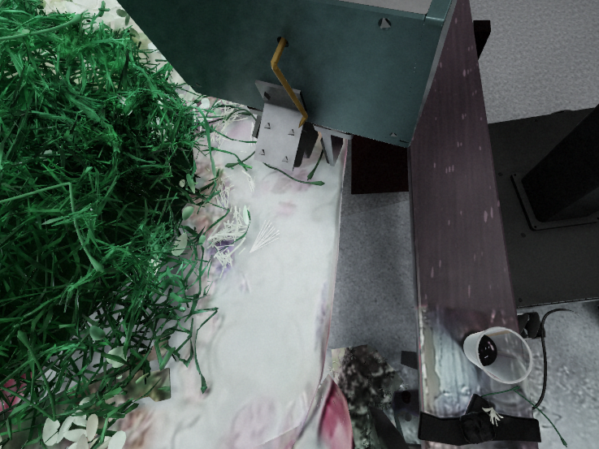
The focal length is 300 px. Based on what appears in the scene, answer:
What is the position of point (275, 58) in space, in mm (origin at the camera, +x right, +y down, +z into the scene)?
(-9, -70, 131)

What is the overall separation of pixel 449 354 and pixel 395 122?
1.436ft

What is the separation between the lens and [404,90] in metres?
0.129

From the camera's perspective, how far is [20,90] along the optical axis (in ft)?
0.695

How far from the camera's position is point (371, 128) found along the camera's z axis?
6.63 inches

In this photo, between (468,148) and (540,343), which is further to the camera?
(540,343)

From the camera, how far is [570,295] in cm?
67.8

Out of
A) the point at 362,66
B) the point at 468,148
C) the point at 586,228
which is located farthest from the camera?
the point at 586,228

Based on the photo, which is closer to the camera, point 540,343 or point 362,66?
point 362,66

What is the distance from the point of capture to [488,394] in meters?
0.417

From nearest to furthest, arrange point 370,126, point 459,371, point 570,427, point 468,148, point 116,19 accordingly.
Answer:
point 370,126
point 116,19
point 459,371
point 468,148
point 570,427

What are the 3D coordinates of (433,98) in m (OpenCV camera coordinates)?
(0.295, -0.270, 0.640)

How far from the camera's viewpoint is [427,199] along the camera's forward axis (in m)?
0.555

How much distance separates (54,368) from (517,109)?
61.74 inches

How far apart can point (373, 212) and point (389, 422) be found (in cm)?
69.0

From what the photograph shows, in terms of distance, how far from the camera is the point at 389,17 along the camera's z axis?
0.101 meters

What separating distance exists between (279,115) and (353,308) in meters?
0.922

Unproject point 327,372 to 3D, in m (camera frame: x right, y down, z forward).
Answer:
(0.098, 0.483, 0.946)

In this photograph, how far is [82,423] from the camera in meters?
0.212

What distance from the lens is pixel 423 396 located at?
1.428ft

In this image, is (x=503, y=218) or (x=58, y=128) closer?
(x=58, y=128)

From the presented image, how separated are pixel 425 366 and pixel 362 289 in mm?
578

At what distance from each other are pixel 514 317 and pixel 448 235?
0.166m
